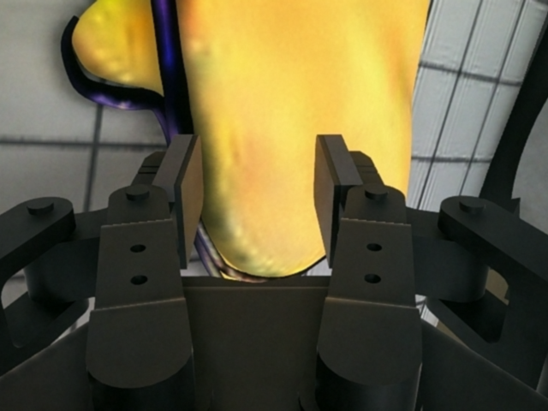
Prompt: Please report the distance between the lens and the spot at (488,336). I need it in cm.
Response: 10.9

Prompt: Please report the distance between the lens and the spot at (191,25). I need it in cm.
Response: 16.8

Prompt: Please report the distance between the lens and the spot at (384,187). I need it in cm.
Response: 11.9

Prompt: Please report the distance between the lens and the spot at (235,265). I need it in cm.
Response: 21.0

